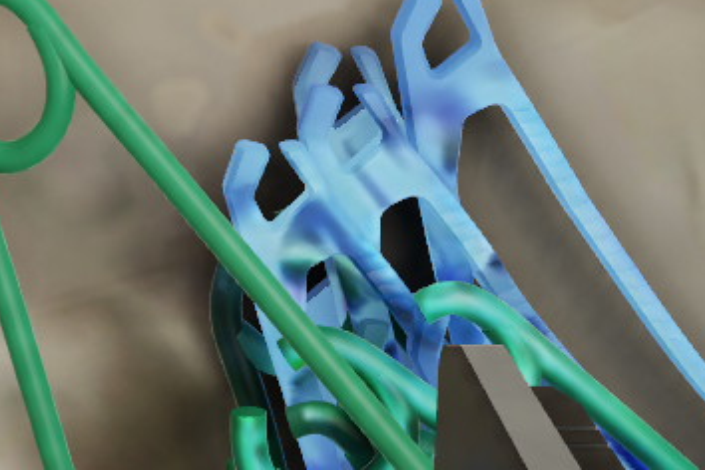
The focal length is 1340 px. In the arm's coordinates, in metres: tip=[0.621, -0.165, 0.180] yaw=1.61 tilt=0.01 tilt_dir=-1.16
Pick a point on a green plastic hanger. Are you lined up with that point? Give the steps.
Green plastic hanger: at (226, 245)
Spot straight below the gripper: (127, 140)
Offset right in the image ≈ 0.022 m
Offset up in the image ≈ -0.023 m
Image right, in the arm's axes = (cos(yaw), sin(yaw)) = (cos(1.61), sin(1.61)) = (-0.039, 0.999)
Image up, in the arm's axes = (-sin(yaw), cos(yaw)) = (-0.999, -0.039)
Move = offset right × image right + offset up × image up = 0.022 × (-0.039, 0.999) + (-0.023) × (-0.999, -0.039) = (0.022, 0.023) m
Goal = tip + move = (0.621, -0.165) + (0.022, 0.023) = (0.643, -0.142) m
Length of the move = √(0.022² + 0.023²) = 0.032 m
Lined up (within 0.02 m)? 0.032 ≥ 0.02, so no
